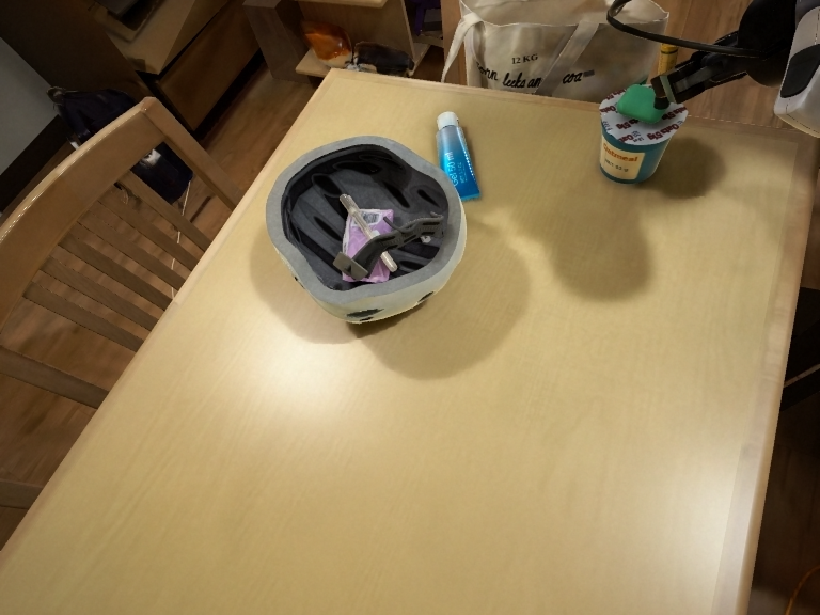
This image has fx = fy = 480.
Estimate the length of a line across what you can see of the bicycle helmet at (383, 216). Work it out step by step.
Physical span: about 20.7 cm
Edge pixels: (288, 270), (450, 179)
Apparent span = sqrt((450 - 288)^2 + (270 - 179)^2) = 186 px
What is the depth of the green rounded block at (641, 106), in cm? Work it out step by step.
Physical span: about 4.1 cm
Edge pixels: (638, 119), (648, 87)
Apparent span = sqrt((648 - 638)^2 + (119 - 87)^2) = 34 px
Depth = focal length * physical span / apparent span = 480 * 4.1 / 34 = 57.9 cm
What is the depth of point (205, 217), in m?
1.869
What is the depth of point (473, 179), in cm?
68.0
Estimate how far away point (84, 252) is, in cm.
78.0
